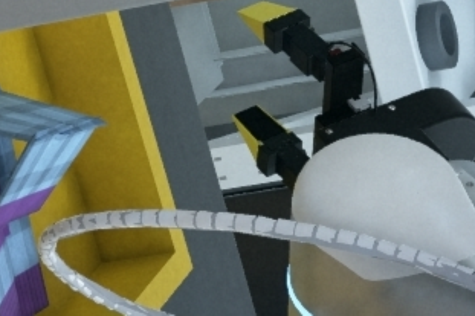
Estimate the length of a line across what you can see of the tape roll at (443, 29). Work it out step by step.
Physical size ≈ 8.0 cm
Opposite edges: (430, 1), (443, 69)
Size in the image = √((443 − 430)² + (69 − 1)²) = 69 px
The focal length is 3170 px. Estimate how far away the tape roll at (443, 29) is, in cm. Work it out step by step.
Distance = focal length × physical size ÷ size in the image = 3170 × 8.0 ÷ 69 = 367.5 cm
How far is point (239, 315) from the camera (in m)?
2.551
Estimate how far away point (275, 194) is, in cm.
381.2
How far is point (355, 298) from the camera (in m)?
1.777
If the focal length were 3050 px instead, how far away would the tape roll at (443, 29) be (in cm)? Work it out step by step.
Distance = focal length × physical size ÷ size in the image = 3050 × 8.0 ÷ 69 = 353.6 cm
